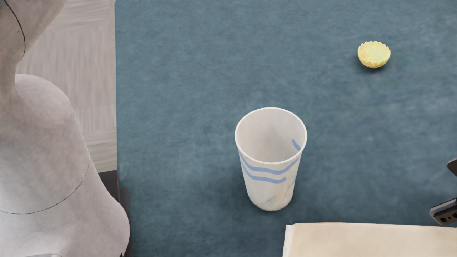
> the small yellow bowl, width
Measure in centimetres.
4.6 centimetres
